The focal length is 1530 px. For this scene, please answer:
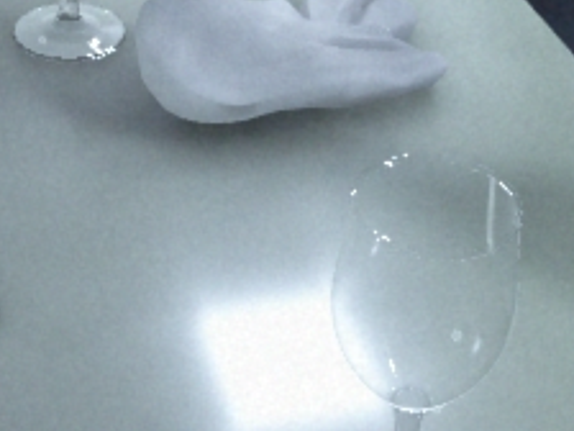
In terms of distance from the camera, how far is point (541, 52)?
2.592 feet

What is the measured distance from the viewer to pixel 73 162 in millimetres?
691

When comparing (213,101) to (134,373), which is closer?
(134,373)

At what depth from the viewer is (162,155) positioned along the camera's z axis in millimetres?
699

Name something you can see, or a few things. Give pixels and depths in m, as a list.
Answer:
- white cloth [352, 29]: 0.752 m

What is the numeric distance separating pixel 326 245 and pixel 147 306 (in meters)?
0.08

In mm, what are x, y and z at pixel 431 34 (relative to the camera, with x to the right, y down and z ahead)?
(76, -95, 799)

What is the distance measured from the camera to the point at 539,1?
3.573 ft

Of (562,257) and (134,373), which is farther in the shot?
(562,257)

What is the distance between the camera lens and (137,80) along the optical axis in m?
0.75

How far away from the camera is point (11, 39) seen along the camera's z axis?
77.3 cm

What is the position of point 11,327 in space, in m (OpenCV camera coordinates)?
(-0.106, 0.043, 0.602)

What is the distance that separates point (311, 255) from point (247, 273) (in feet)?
0.10

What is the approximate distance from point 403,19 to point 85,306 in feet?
0.83

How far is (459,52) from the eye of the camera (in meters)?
0.79

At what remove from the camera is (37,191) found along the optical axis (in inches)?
26.51

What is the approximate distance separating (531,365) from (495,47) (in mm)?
244
